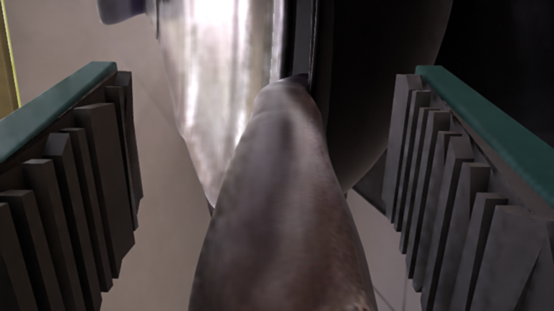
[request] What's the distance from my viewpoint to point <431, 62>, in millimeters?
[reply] 190 millimeters from the camera.
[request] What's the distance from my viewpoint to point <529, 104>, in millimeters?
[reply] 178 millimeters from the camera.
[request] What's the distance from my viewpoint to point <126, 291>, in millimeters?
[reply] 458 millimeters from the camera.
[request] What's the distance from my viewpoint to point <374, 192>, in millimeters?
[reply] 303 millimeters from the camera.
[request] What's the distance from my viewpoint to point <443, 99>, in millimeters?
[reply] 64 millimeters from the camera.
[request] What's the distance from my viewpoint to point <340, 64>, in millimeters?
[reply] 135 millimeters from the camera.
